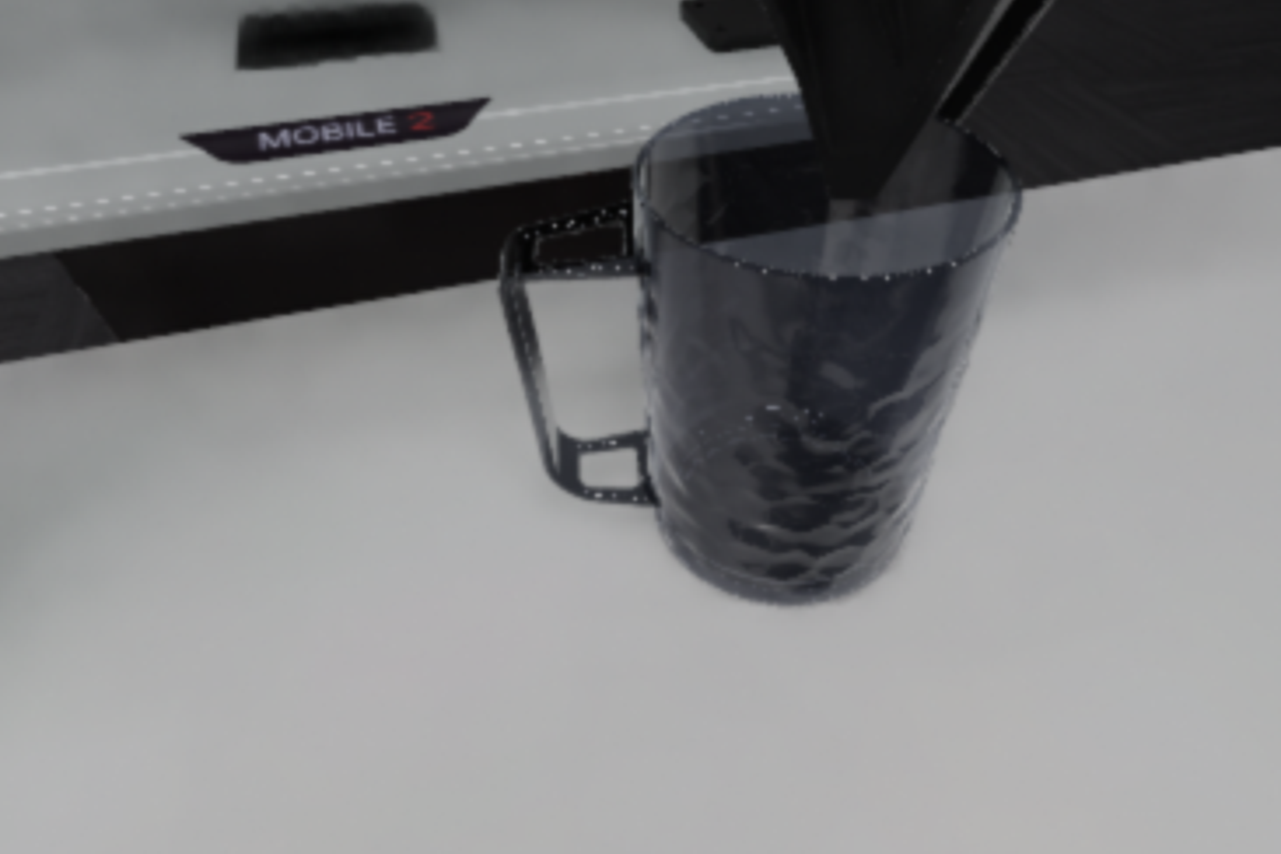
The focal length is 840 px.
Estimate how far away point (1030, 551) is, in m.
0.23
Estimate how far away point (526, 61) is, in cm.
46.4
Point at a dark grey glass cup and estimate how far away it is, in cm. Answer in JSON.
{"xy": [796, 369], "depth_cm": 15.6}
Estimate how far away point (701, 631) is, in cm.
21.2
